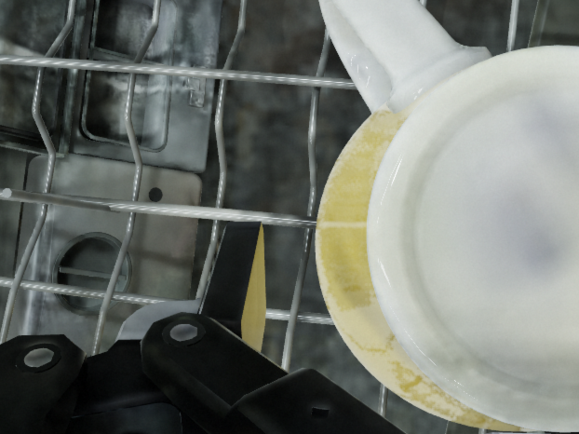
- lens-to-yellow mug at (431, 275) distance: 132 millimeters
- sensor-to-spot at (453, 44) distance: 152 millimeters
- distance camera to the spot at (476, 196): 132 millimeters
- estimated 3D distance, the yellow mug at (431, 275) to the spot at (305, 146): 329 millimeters
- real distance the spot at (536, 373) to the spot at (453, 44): 63 millimeters
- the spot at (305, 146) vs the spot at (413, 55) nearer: the spot at (413, 55)
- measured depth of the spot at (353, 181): 154 millimeters
